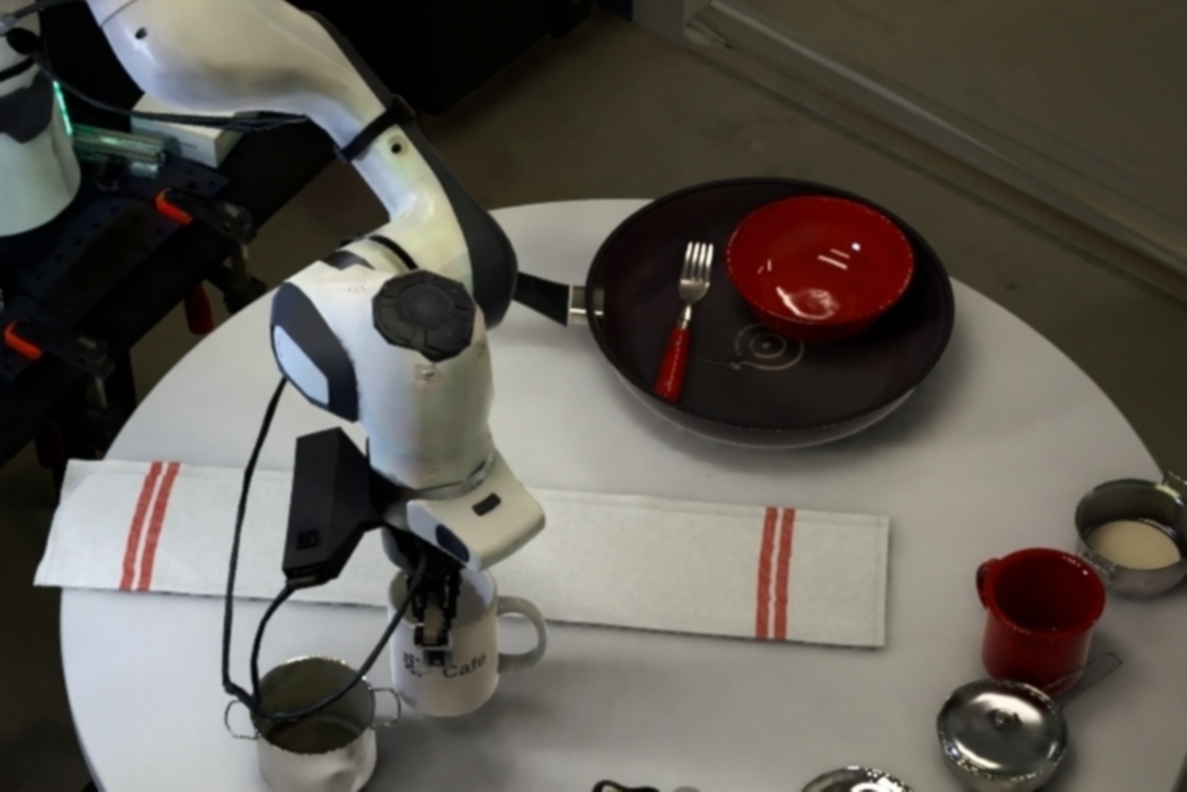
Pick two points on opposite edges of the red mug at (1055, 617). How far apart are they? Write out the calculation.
True span ≈ 8.9 cm
Edge pixels: (985, 622), (1100, 614)
Apparent span = √((1100 − 985)² + (622 − 614)²) = 115 px
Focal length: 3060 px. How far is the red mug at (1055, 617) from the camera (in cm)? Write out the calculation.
Depth = focal length × true span ÷ apparent span = 3060 × 8.9 ÷ 115 = 236.8 cm
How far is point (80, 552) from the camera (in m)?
2.48
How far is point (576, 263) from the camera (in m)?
2.72
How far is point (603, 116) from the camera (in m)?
4.01
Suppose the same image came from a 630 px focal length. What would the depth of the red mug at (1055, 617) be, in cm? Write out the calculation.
Depth = focal length × true span ÷ apparent span = 630 × 8.9 ÷ 115 = 48.8 cm
